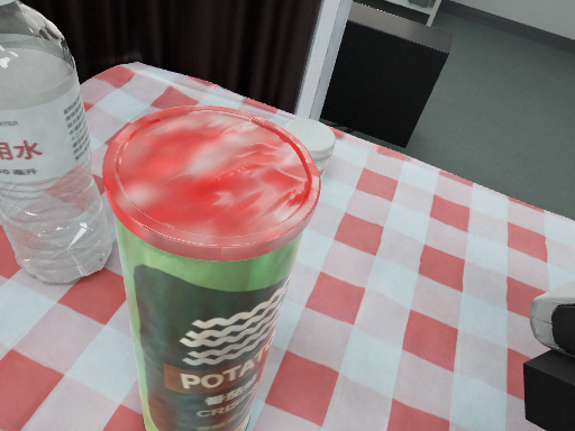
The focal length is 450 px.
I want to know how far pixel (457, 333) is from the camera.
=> Roughly 14.2 inches
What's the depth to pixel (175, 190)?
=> Roughly 5.3 inches
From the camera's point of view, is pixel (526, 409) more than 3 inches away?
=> Yes
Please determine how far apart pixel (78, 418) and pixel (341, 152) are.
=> Roughly 14.1 inches
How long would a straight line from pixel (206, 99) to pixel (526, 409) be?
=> Roughly 17.7 inches
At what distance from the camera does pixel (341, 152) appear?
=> Roughly 19.8 inches
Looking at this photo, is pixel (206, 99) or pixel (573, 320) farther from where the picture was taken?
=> Pixel (206, 99)
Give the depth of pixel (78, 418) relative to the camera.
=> Roughly 10.5 inches
